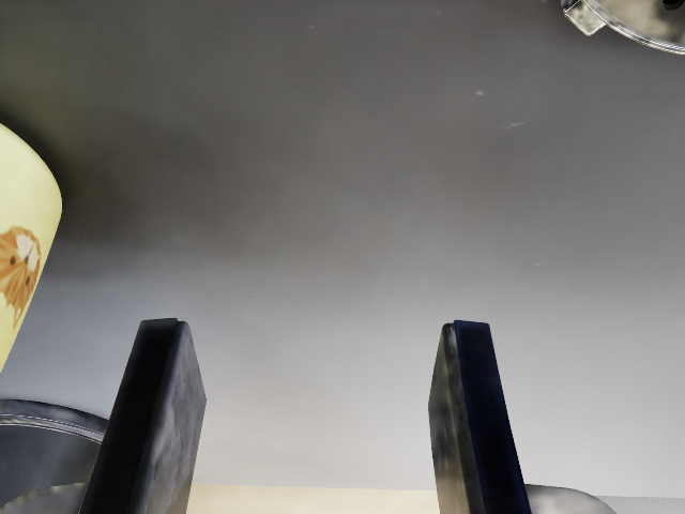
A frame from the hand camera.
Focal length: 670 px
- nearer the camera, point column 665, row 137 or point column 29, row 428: Point column 665, row 137.
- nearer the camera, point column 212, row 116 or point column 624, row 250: Point column 212, row 116.
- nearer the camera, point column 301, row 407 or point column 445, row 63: Point column 445, row 63.
